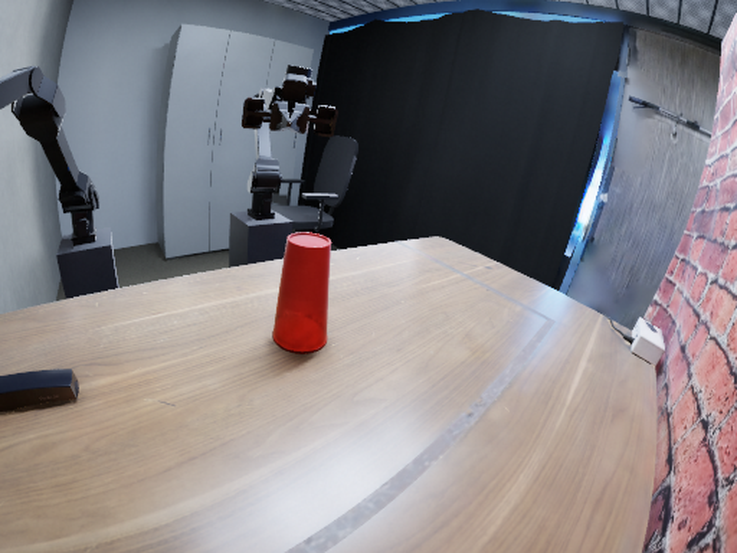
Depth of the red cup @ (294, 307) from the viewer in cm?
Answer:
about 36 centimetres
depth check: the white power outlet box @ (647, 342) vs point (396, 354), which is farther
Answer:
the white power outlet box @ (647, 342)
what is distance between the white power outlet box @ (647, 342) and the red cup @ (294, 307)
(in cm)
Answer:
about 69 centimetres
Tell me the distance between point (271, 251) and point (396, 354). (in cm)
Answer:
about 59 centimetres
